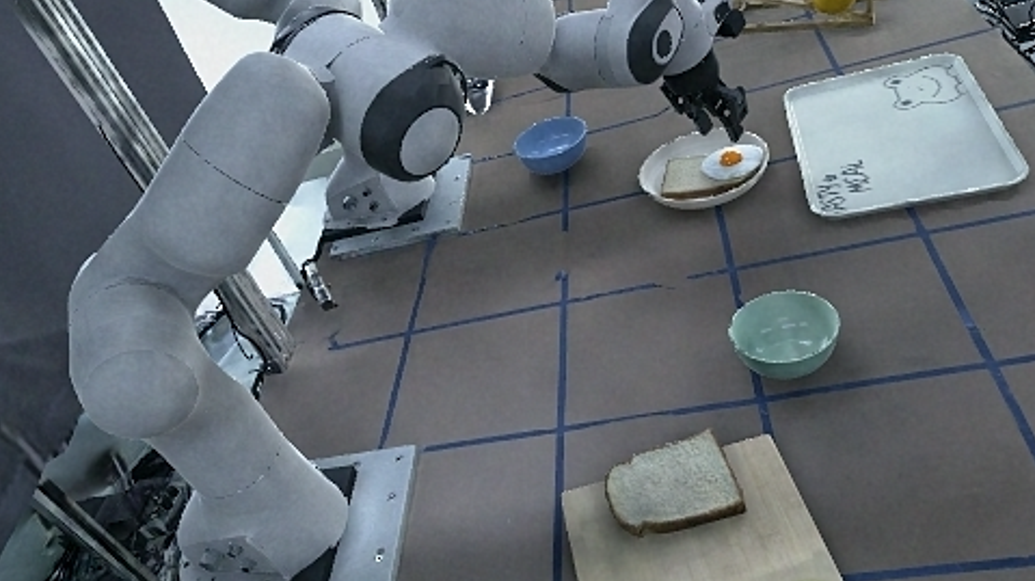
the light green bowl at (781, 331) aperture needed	0.118 metres
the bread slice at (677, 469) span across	0.134 metres
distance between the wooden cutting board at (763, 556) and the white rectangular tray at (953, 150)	0.715 metres
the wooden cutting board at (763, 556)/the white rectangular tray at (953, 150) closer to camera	the wooden cutting board
